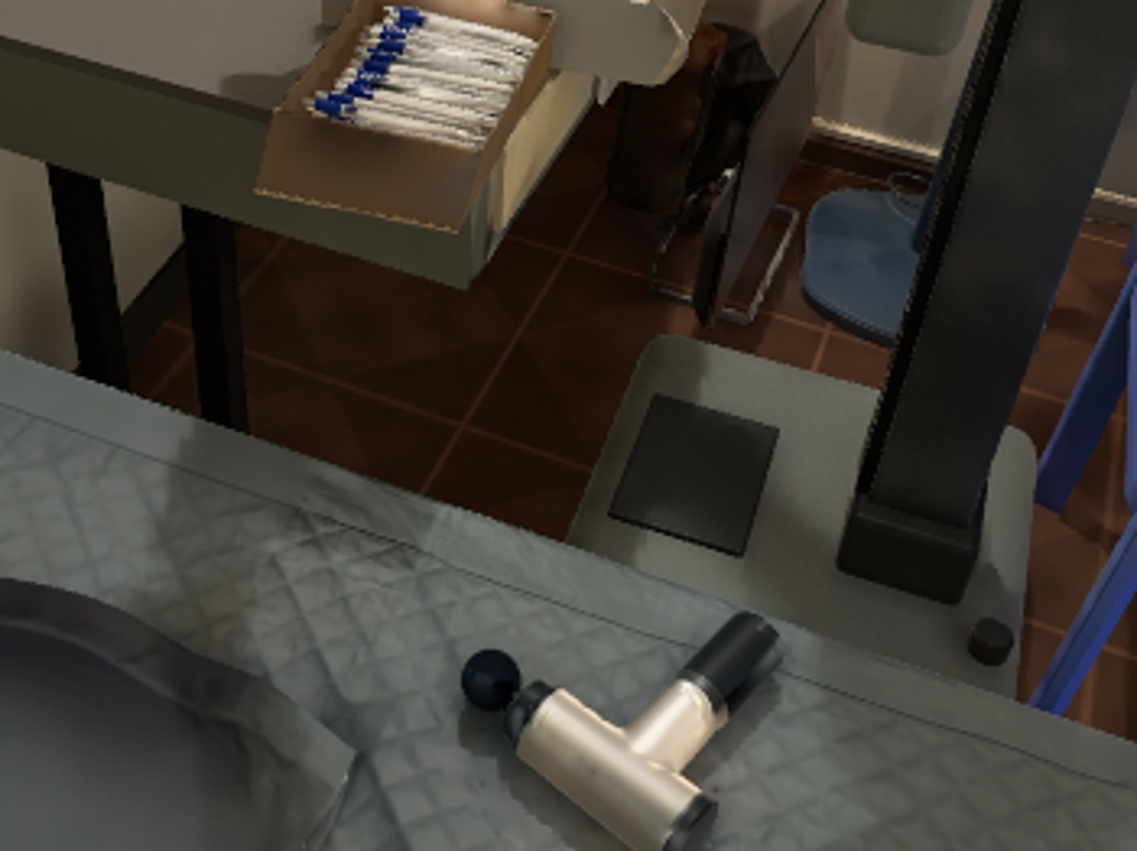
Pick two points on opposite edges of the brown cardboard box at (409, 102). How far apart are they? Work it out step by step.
Real size ≈ 18.2 cm
Edges: (299, 80), (516, 125)
Size in the image = √((516 - 299)² + (125 - 80)²) = 222 px
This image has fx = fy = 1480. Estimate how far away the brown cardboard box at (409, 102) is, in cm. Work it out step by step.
Distance from the camera = focal length · real size / size in the image = 1480 · 18.2 / 222 = 121.3 cm
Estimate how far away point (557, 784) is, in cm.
103.5
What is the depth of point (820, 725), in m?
1.106
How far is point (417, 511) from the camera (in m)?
1.258
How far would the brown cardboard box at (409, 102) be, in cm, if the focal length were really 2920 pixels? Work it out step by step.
Distance from the camera = focal length · real size / size in the image = 2920 · 18.2 / 222 = 239.4 cm
